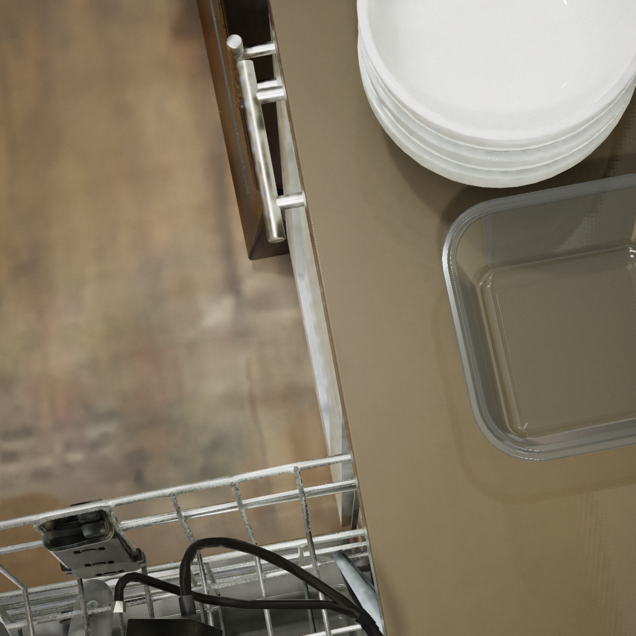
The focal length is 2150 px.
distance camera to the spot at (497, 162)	1.2m
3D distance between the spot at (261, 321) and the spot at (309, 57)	0.9m
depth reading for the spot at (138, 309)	2.2m
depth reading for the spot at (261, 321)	2.2m
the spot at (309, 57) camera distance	1.3m
